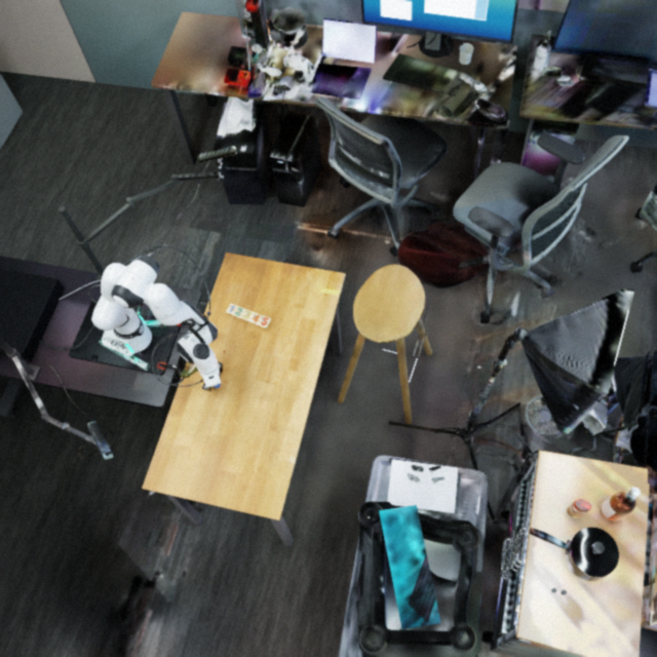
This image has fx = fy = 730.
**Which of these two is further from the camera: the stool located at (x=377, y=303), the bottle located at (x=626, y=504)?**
the stool

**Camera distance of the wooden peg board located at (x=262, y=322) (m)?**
~3.36 metres

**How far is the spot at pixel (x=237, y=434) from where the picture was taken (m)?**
~3.13 metres

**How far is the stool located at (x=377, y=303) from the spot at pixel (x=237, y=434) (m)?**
~0.86 metres

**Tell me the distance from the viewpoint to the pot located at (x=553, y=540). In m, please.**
~2.60 metres

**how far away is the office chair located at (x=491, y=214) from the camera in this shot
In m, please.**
~3.59 metres

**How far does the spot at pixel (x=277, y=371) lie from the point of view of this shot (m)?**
~3.25 metres

